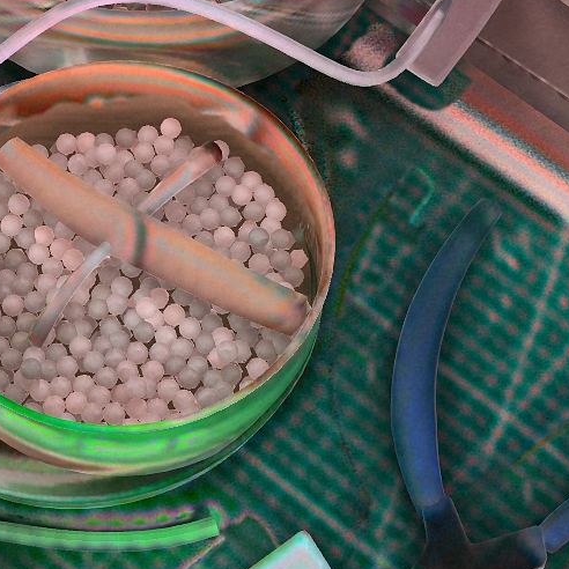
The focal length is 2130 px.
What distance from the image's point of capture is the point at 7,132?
54.5 cm

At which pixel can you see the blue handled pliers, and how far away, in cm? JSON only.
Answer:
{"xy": [501, 560], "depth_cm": 50.6}

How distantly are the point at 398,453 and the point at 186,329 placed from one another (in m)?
0.060

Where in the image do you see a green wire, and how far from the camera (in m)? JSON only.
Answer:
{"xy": [186, 530], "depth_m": 0.514}

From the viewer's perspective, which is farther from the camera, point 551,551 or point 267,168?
point 267,168

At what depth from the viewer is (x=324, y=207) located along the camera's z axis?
522 millimetres

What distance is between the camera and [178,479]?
0.512 metres

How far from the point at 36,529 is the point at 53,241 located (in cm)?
7.4

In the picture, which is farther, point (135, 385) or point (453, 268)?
point (453, 268)

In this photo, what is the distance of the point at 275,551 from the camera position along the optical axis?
51.3 centimetres

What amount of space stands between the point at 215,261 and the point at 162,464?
0.051m

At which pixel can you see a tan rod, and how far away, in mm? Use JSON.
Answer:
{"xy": [145, 238], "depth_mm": 520}

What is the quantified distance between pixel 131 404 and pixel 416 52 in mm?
126

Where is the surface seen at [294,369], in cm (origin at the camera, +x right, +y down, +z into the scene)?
(0.2, 2.1, 52.0)

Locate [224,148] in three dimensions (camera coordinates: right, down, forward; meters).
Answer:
(-0.015, -0.035, 0.549)

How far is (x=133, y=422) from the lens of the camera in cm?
51.2

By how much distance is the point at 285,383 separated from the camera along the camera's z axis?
20.44 inches

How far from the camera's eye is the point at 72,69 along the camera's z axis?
53.8 cm

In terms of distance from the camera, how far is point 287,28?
0.558 metres
